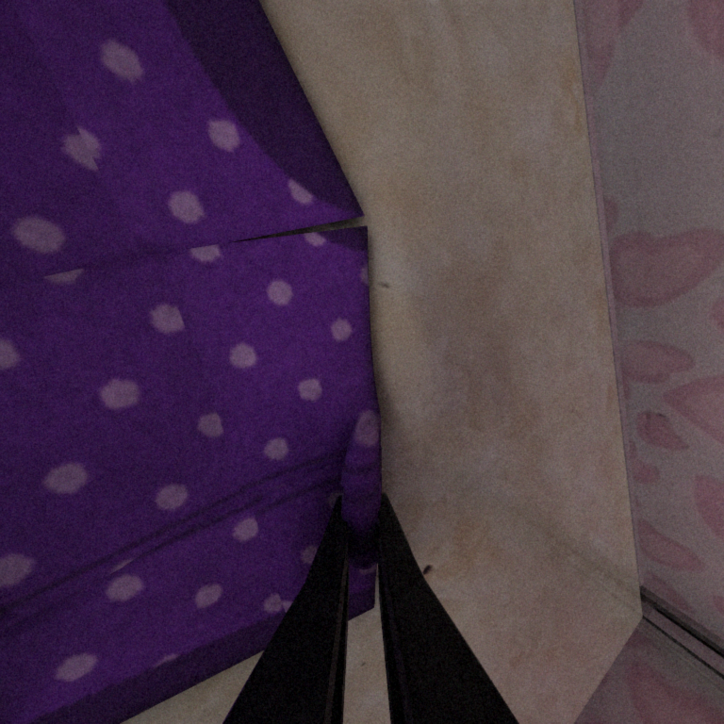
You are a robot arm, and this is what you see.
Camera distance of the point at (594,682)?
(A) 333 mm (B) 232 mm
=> B
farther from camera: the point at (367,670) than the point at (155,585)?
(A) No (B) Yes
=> B
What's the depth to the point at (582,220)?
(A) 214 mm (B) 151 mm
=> B
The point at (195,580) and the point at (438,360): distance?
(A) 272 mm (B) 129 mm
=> B
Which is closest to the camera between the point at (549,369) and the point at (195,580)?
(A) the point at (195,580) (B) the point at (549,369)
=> A
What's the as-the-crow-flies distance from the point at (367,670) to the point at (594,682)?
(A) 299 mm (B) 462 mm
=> A
